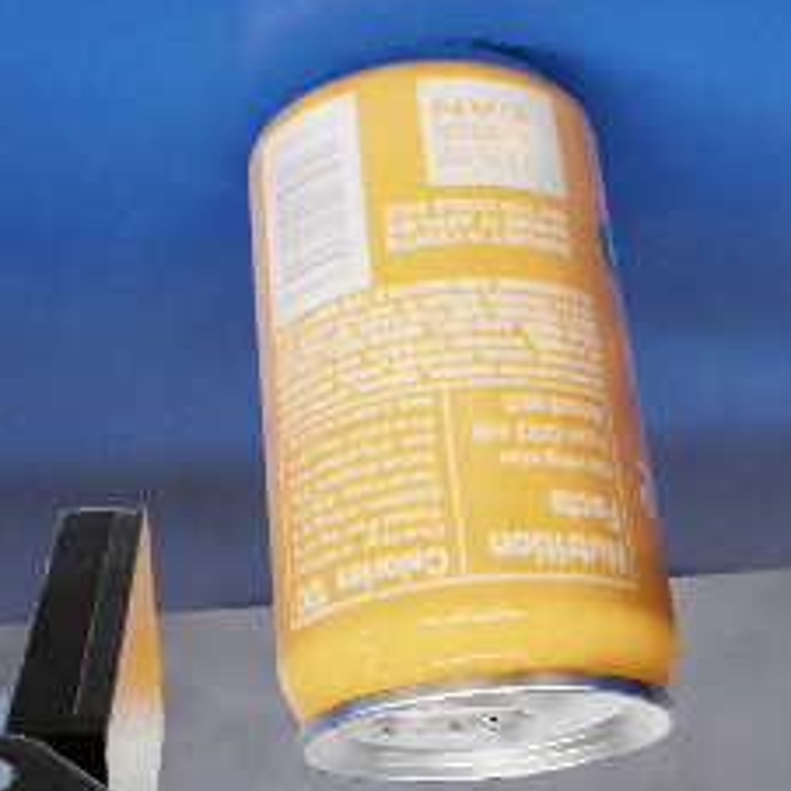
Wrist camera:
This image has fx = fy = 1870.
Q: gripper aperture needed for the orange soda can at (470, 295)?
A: Roughly 5.6 cm.
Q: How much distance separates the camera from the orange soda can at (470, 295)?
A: Roughly 27.1 cm.
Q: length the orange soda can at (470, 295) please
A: Roughly 11.4 cm.
